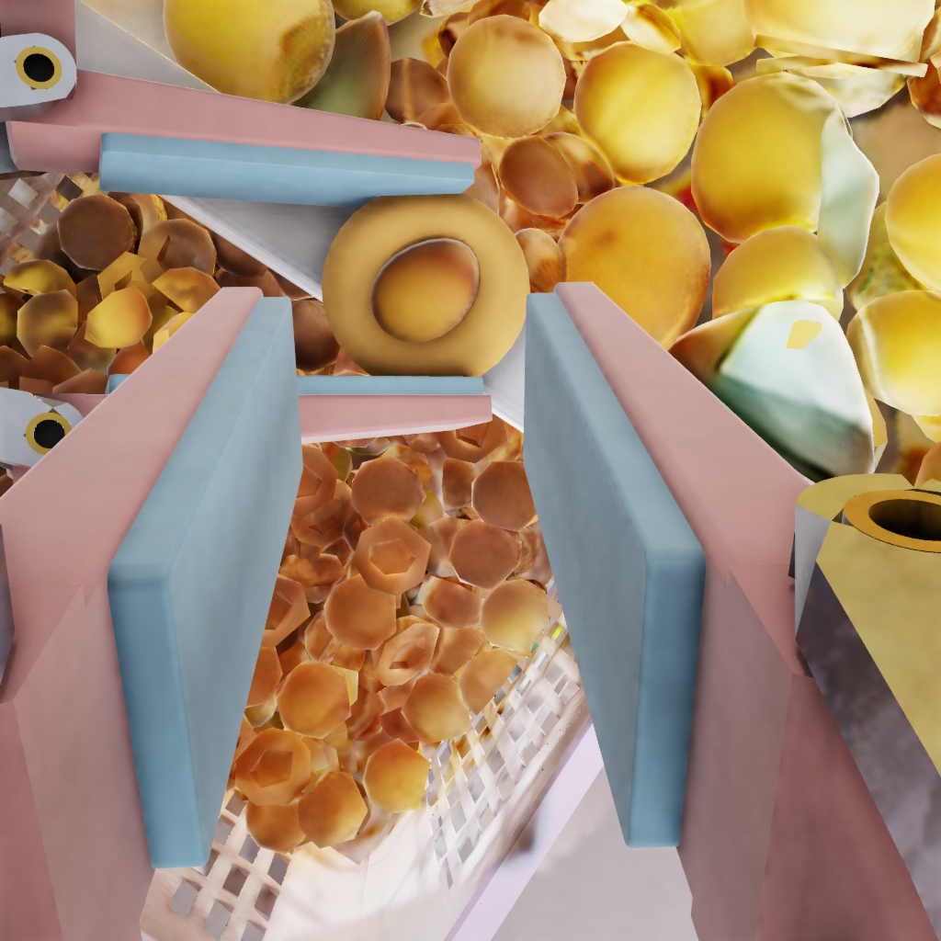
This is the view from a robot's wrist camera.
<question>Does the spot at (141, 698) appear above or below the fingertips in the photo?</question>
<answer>The spot at (141, 698) appears below the fingertips in the photo.</answer>
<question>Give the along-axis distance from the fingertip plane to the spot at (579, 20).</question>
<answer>About 13.1 cm along the axis.</answer>
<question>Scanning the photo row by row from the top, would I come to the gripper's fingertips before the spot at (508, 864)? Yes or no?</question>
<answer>Yes.</answer>
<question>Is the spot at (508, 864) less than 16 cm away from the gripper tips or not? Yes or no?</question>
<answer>no</answer>
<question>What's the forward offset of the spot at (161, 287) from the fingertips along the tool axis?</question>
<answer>The spot at (161, 287) is 35.2 cm ahead.</answer>
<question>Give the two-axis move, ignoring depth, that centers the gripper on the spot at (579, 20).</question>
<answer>Shift 3.6 cm to the right and 3.7 cm up.</answer>
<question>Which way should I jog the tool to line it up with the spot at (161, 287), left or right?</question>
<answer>Left, that's it.</answer>
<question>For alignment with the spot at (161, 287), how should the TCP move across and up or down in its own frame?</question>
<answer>Aligning the claw with the spot at (161, 287) in the end effector's frame takes 11.0 cm to the left and 6.8 cm down.</answer>
